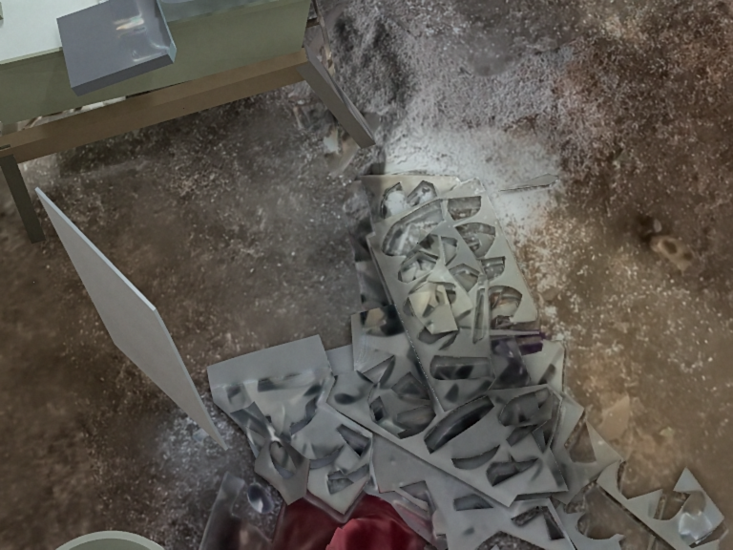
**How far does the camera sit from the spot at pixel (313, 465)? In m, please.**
2.27 meters

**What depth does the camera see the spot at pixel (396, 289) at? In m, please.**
2.34 meters

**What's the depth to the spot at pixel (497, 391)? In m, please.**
2.25 meters

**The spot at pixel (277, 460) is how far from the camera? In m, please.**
2.27 meters

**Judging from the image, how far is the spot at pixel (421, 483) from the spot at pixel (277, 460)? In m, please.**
0.22 meters

